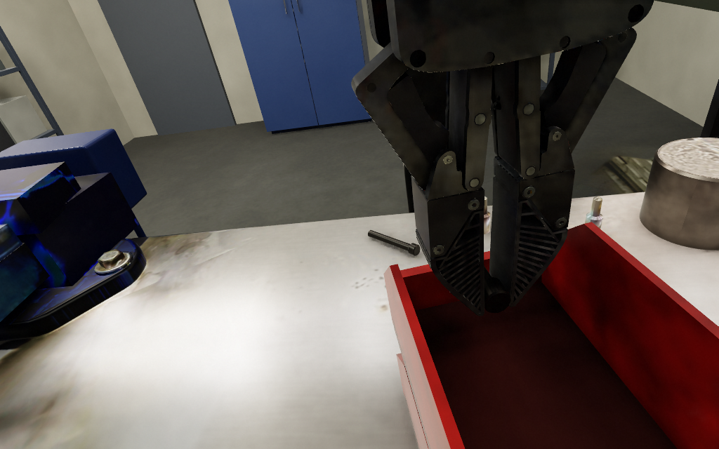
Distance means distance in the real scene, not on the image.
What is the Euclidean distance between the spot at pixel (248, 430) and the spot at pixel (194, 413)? 5.1cm
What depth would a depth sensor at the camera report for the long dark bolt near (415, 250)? 42.4cm
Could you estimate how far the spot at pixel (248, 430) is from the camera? 29.3cm
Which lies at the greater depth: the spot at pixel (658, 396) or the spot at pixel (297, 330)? The spot at pixel (297, 330)
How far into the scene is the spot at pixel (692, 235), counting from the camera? 36.8cm
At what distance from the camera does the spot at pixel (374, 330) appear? 35.3cm
